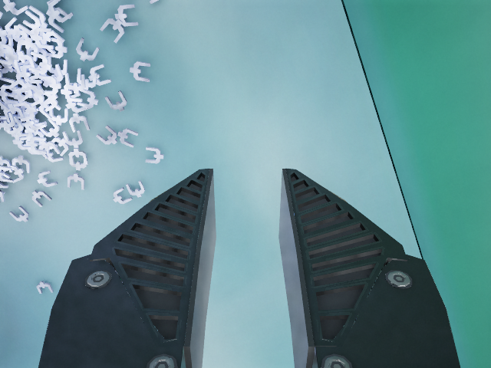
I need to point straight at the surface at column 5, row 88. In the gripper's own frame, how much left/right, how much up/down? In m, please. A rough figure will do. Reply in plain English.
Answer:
Aligning the claw with the surface at column 5, row 88 in the tool frame takes 0.09m left and 0.03m up.
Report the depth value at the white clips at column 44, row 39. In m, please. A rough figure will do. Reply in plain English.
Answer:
The distance between the lens and the white clips at column 44, row 39 is 0.15m.
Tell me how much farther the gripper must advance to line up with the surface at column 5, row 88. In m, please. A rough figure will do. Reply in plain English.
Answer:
Counting only the direction the gripper points, the surface at column 5, row 88 is ahead of the jaw tips by 0.03m.
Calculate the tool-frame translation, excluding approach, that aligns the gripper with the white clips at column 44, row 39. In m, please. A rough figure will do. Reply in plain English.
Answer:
The lateral and vertical move bringing the gripper in line with the white clips at column 44, row 39 is 0.07m left and 0.04m up.
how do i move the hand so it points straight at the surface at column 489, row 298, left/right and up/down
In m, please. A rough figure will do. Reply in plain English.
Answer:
For the TCP to aim directly at the surface at column 489, row 298, the required in-plane correction is 0.12m right and 0.08m down.
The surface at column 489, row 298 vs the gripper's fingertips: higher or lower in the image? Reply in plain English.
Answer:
The surface at column 489, row 298 is lower in the image.
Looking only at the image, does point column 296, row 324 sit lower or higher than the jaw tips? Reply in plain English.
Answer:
Point column 296, row 324 is lower in the image.
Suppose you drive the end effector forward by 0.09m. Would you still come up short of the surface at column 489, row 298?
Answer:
No
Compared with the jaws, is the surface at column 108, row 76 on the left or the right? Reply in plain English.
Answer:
Horizontally, the surface at column 108, row 76 is offset from the gripper to the left.
